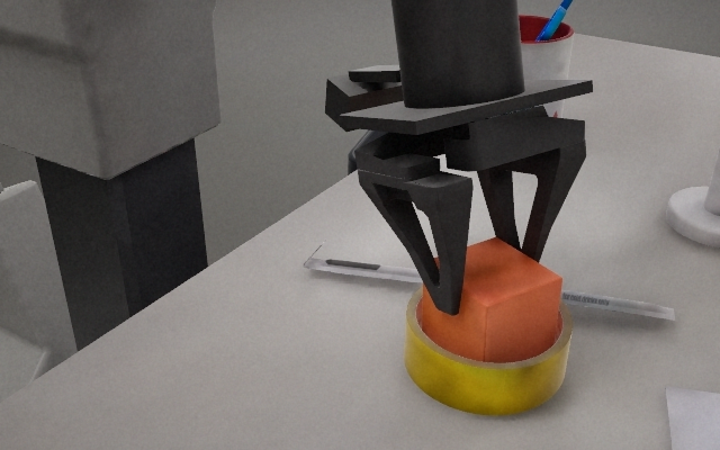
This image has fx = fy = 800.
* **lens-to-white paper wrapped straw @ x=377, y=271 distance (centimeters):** 48.9
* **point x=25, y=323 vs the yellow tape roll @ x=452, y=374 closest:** yellow tape roll @ x=452, y=374
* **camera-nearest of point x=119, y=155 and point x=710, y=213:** point x=710, y=213
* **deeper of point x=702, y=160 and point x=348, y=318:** point x=702, y=160
